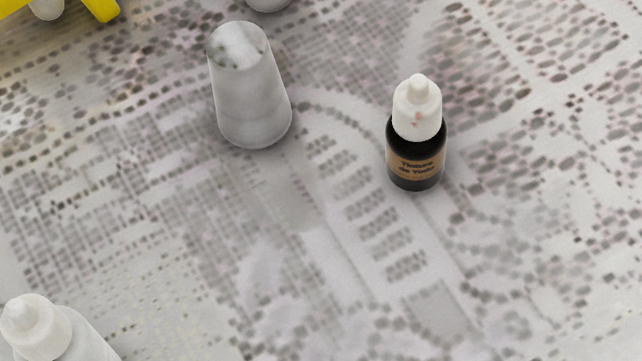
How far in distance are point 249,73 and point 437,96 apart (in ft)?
0.231

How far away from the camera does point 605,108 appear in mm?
402

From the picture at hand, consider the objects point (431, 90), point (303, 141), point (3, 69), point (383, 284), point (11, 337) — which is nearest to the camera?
point (11, 337)

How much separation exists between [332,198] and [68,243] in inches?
4.23

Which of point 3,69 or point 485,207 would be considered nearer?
point 485,207

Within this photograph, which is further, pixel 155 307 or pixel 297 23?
pixel 297 23

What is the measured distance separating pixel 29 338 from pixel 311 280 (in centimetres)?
11.8

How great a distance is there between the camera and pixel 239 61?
0.359 meters

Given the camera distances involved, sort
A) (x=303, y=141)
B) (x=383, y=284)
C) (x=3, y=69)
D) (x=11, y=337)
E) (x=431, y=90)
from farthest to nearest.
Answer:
(x=3, y=69), (x=303, y=141), (x=383, y=284), (x=431, y=90), (x=11, y=337)

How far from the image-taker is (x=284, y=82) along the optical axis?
418 mm

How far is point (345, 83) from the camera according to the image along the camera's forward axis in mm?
415

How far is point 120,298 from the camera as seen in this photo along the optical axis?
0.379 m

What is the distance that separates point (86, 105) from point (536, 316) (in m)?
0.207

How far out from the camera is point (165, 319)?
37.4 centimetres

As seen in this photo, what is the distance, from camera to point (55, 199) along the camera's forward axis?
0.400 metres

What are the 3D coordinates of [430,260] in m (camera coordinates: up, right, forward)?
(-0.031, 0.042, 0.377)

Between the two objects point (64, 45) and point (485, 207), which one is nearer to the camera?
point (485, 207)

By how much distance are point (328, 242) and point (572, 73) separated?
128 mm

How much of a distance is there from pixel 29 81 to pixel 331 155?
0.139 m

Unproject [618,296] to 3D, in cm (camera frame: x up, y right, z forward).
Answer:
(-4.4, 11.2, 36.6)

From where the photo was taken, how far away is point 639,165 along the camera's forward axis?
0.389 meters

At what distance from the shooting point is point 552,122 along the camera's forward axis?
1.314 feet

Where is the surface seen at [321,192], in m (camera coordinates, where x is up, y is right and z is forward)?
(-0.005, 0.000, 0.393)
